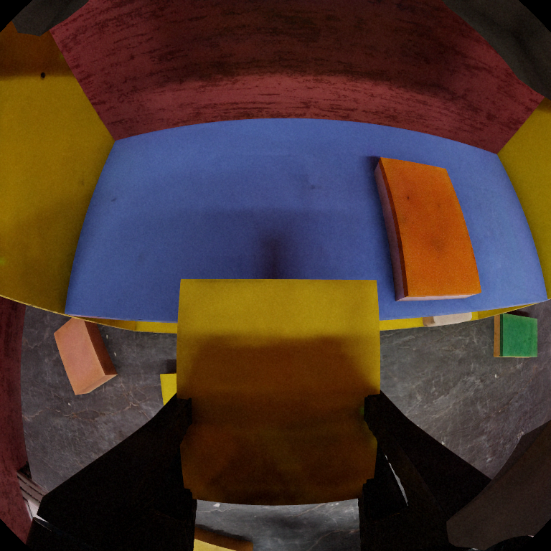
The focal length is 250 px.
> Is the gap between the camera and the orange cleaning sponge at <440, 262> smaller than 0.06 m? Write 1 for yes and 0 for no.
0
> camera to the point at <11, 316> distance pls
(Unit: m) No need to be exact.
Maybe 0.31 m.
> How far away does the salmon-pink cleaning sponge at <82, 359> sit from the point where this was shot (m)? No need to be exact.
The depth is 0.26 m.
